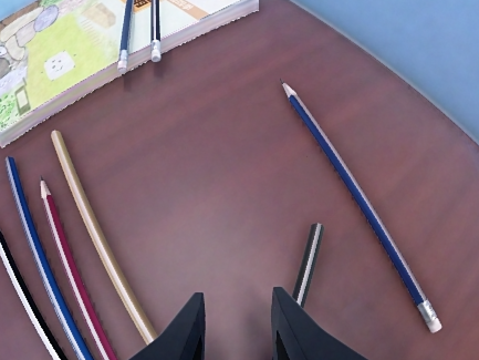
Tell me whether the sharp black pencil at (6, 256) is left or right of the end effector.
Left
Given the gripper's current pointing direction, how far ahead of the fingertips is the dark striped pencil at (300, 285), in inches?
Roughly 1.6 in
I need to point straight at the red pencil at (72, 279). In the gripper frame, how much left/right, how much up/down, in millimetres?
84 mm left, 28 mm down
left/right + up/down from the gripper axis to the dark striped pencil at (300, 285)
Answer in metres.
0.031 m right, 0.028 m down
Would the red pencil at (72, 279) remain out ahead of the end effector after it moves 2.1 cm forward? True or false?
True
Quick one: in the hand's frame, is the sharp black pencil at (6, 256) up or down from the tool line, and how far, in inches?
0.9 in down
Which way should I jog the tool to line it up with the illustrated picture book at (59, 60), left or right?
Left
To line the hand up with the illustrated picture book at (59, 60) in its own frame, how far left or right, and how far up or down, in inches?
5.3 in left, 3.0 in up
